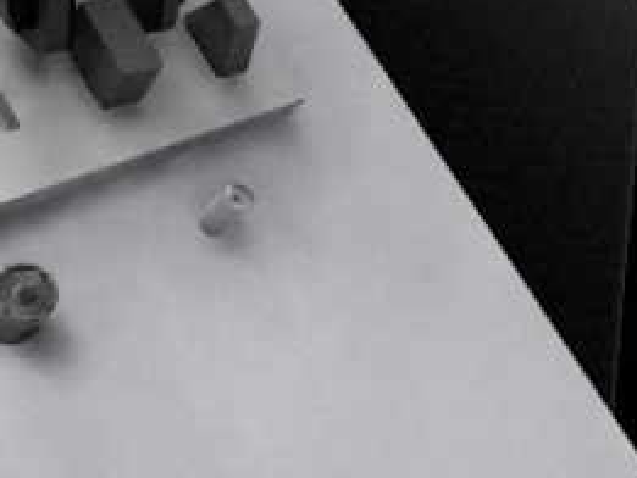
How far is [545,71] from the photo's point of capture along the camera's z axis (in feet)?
1.08

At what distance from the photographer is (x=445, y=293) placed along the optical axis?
0.712 ft

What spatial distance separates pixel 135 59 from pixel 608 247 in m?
0.22

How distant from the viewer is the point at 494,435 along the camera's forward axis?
0.20 m

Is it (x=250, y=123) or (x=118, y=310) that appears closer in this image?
(x=118, y=310)

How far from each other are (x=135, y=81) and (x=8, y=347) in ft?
0.22

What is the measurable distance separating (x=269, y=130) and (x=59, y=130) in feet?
0.22

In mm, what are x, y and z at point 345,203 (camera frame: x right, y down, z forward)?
(8, -11, 208)

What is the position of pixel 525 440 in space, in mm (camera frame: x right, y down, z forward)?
(61, 60, 211)

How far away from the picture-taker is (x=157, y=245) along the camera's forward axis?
164 millimetres

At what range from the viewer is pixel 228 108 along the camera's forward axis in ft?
0.60

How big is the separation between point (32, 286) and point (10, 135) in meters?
0.04

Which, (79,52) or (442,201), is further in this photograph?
(442,201)

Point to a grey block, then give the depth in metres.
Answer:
[113,71], 0.150 metres

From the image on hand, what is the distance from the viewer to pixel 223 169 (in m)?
0.19

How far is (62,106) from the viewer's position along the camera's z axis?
0.15 m

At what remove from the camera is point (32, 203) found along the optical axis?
14.8 centimetres

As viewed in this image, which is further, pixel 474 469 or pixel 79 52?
pixel 474 469
